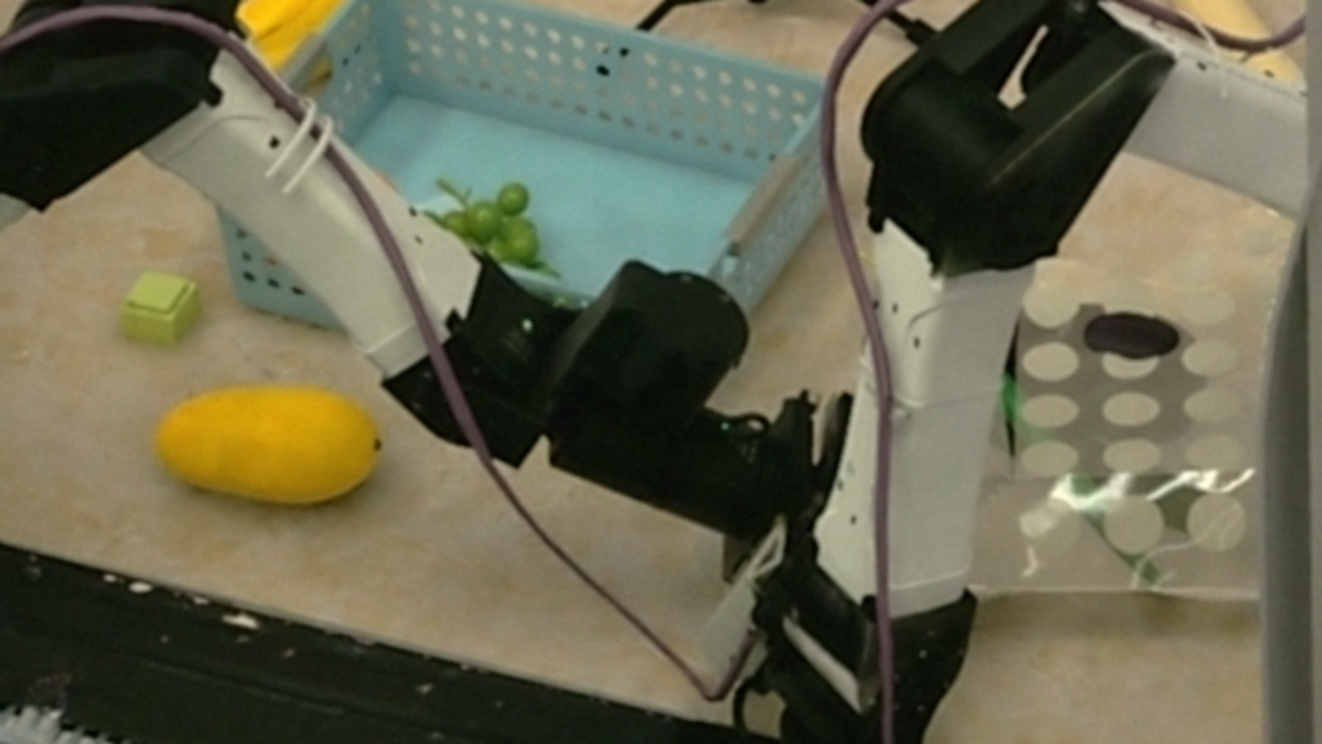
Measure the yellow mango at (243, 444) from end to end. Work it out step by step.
Real size ~ 12.2 cm
Endpoints: (154, 444), (383, 444)
Size in the image = 383 - 154 = 229 px
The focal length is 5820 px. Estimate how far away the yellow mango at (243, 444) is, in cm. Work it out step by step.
Distance = focal length * real size / size in the image = 5820 * 12.2 / 229 = 310.1 cm
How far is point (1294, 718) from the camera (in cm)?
231.6
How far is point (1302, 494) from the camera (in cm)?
226.2
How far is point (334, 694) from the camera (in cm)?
293.7
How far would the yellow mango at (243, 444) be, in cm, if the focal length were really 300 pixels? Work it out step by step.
Distance = focal length * real size / size in the image = 300 * 12.2 / 229 = 16.0 cm
